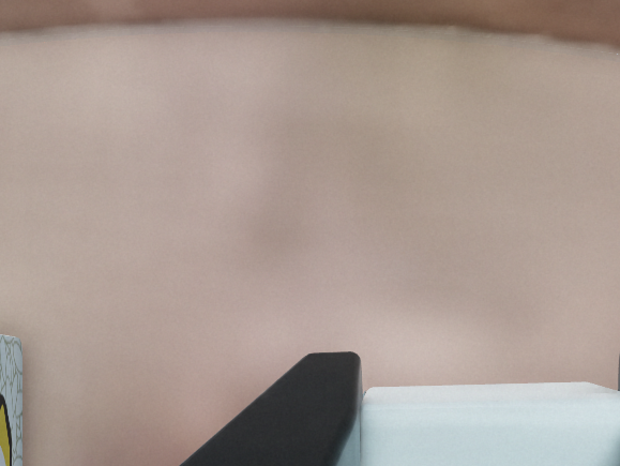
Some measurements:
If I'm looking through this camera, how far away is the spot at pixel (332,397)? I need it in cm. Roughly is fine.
9 cm.

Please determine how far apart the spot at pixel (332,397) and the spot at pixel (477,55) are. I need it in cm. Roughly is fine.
8 cm.

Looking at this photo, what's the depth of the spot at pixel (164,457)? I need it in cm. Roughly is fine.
16 cm.

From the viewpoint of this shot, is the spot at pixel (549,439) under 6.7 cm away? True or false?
False.

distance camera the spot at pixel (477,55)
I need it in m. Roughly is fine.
0.16 m.

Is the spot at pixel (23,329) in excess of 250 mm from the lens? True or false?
False.

